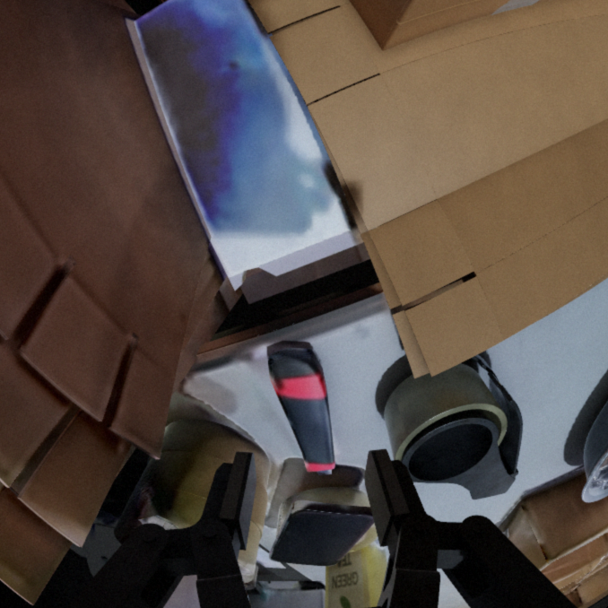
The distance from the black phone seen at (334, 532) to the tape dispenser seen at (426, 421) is 177 mm.
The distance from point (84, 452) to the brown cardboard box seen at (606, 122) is 425 mm.
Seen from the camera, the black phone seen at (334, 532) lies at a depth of 270 mm.
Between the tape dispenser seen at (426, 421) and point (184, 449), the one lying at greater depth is point (184, 449).
